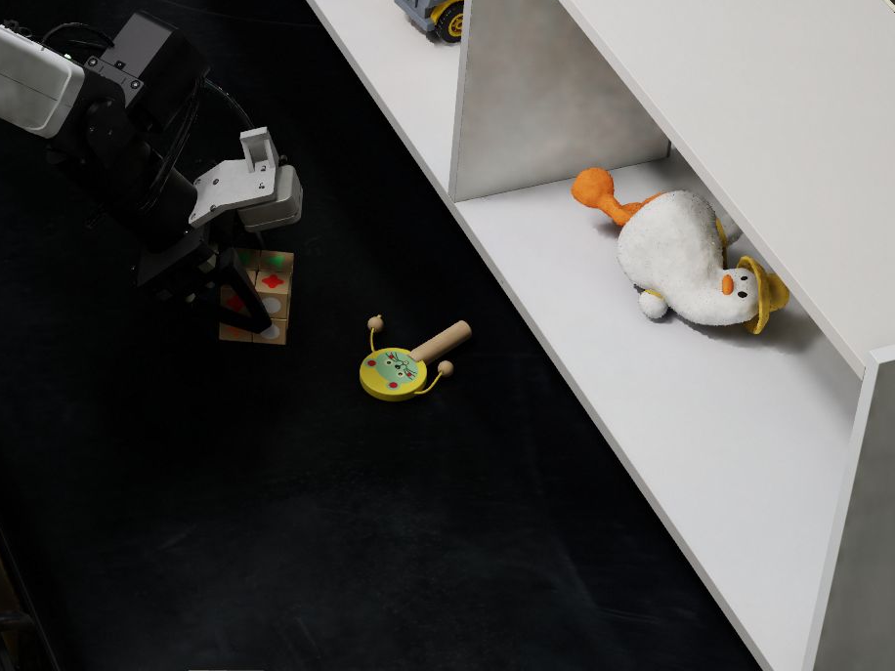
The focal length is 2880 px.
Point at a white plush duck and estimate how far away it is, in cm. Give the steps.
Position in the image: (684, 248)
Edges: (631, 283), (716, 216)
Apparent size = √((716 - 631)² + (283 - 216)²) = 108 px
Actual size ≈ 7.8 cm
Depth = focal length · actual size / apparent size = 2880 · 7.8 / 108 = 208.0 cm
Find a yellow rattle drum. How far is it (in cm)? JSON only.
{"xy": [382, 376], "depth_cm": 215.1}
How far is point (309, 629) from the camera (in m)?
1.96
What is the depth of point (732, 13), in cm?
190.6
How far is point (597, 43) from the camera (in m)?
1.88
